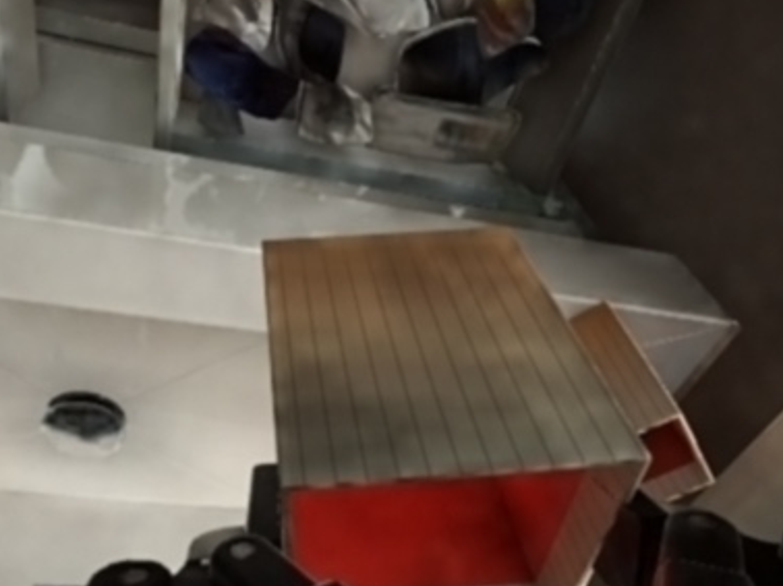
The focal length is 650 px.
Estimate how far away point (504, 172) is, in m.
0.527
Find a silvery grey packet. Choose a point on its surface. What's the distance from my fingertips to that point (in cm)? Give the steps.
Where the fingertips would meet: pixel (415, 474), depth ≈ 17.0 cm
Silvery grey packet: pixel (322, 116), depth ≈ 48.2 cm
Forward = object depth - fingertip depth = 48.2 - 17.0 = 31.2 cm
Right of the fingertips ≈ -1.8 cm
Down from the fingertips ≈ -22.3 cm
Distance = √(forward² + right² + down²) = √(31.2² + (-1.8)² + (-22.3)²) = 38.4 cm
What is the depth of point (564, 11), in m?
0.442
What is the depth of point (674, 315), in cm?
35.0
